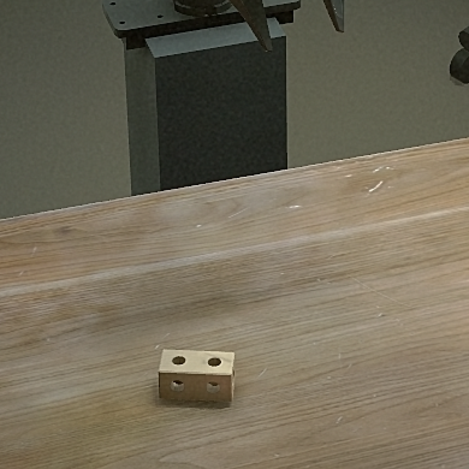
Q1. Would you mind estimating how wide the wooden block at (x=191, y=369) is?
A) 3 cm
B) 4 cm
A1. B

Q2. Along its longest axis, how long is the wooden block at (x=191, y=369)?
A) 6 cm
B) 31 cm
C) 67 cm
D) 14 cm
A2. A

